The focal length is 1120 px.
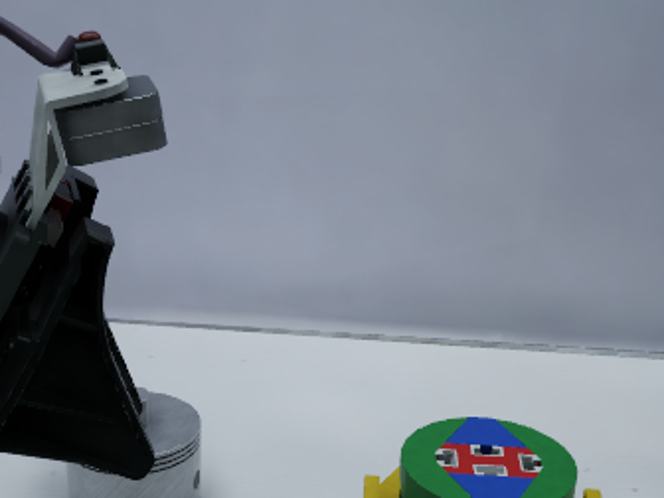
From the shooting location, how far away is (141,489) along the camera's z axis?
0.677 m

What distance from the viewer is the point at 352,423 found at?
0.832m

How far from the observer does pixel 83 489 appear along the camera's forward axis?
2.247 feet

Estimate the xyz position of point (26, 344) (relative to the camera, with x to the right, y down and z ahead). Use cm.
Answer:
(-12.2, 3.9, 45.0)

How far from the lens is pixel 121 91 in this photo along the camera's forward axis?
446 millimetres

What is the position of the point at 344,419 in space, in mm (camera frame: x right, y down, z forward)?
(10, 129, 837)

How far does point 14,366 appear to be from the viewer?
1.482ft

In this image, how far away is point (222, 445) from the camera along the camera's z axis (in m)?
0.794

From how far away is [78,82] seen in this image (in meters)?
0.458

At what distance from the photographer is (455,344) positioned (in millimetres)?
1012

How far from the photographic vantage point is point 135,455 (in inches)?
19.80

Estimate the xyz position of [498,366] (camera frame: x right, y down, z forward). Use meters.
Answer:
(0.140, 0.099, 0.934)

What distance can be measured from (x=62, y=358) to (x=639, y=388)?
570 mm
